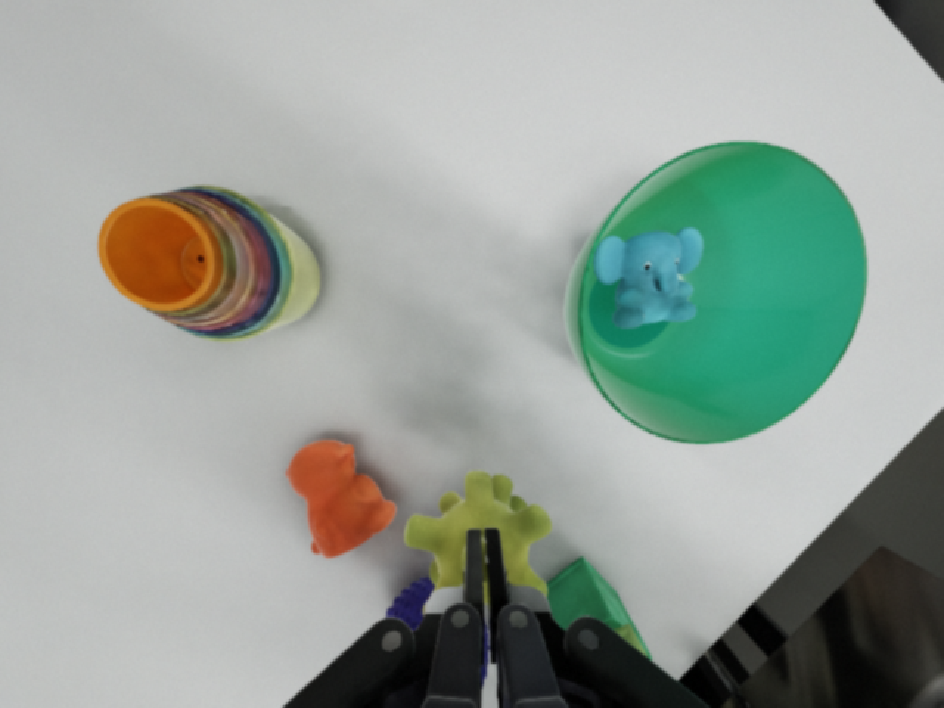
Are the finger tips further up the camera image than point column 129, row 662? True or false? true
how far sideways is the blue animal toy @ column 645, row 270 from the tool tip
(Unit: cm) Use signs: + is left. -10.9
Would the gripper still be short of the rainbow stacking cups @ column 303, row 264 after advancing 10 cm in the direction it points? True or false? false
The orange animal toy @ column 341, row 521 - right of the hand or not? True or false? false
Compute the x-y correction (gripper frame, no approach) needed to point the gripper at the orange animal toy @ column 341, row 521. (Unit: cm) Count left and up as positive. [9.5, -3.4]
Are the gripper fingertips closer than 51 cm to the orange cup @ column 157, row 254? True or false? true
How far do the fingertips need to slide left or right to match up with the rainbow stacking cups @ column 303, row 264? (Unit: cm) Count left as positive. 11.1
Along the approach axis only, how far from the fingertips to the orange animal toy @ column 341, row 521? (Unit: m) 0.070
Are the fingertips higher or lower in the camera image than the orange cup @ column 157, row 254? lower
